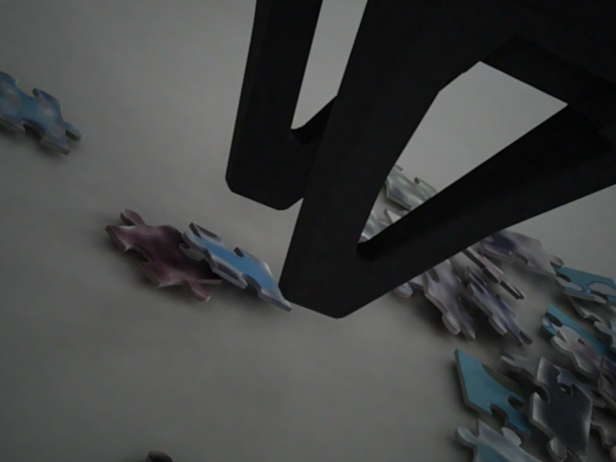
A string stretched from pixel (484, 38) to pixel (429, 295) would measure 11.1 cm.
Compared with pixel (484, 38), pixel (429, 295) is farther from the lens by 10.2 cm.
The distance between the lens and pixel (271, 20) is 36.8 cm.
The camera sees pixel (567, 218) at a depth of 53.4 cm.
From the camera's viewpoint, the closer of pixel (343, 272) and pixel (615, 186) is pixel (343, 272).
